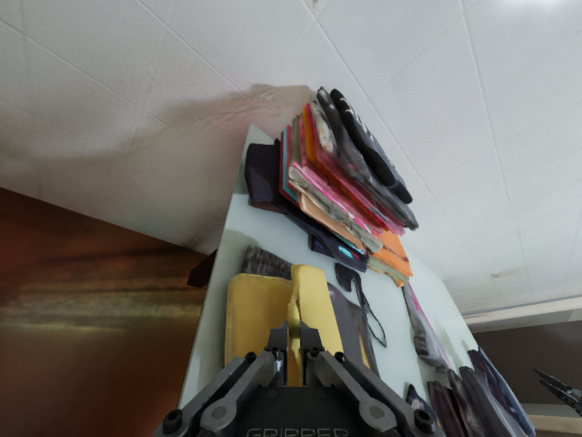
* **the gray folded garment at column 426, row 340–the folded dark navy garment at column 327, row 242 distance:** 40.8 centimeters.
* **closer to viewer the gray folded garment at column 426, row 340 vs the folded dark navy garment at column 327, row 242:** The folded dark navy garment.
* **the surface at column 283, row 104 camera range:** 46.0 centimeters.
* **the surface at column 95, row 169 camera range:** 58.5 centimeters.
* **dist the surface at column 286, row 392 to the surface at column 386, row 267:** 55.9 centimeters.
